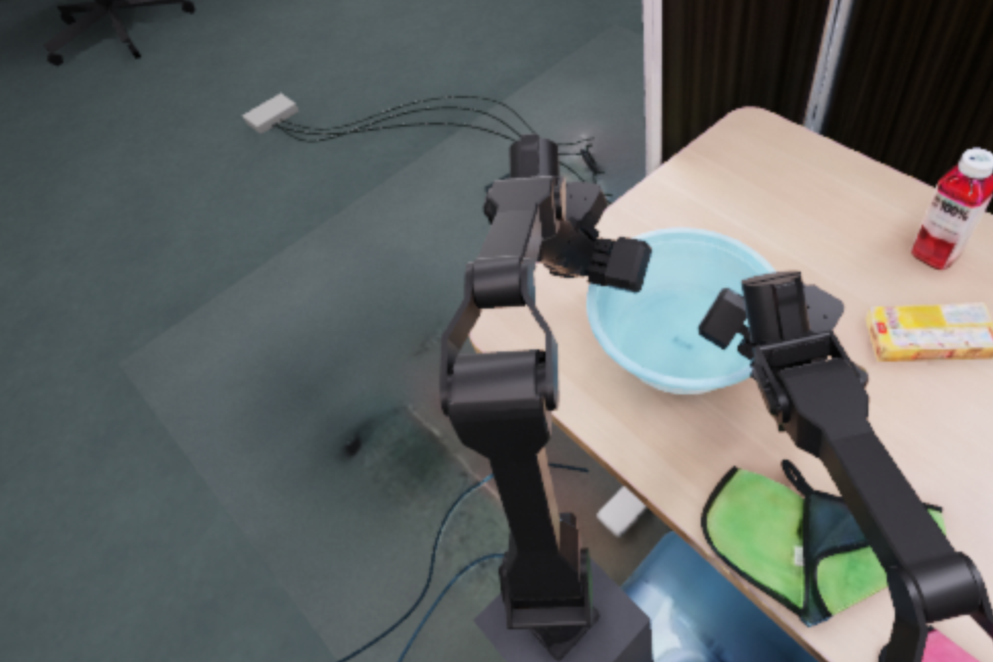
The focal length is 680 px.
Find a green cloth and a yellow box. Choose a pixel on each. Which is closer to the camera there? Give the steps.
Green cloth: pixel (842, 569), depth ≈ 73.0 cm
Yellow box: pixel (922, 332), depth ≈ 90.0 cm
Compare the depths: 73.0 < 90.0
Closer: green cloth
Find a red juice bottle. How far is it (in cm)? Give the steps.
Position in the image: (934, 248)
Opposite edges: (930, 205), (976, 228)
Apparent size = sqrt((976 - 930)^2 + (228 - 205)^2) = 51 px
Real size ≈ 6.6 cm
Distance from the camera = focal length * real size / apparent size = 680 * 6.6 / 51 = 88.0 cm
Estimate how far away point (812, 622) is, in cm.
71.0
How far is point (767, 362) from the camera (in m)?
0.61
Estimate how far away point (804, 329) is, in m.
0.64
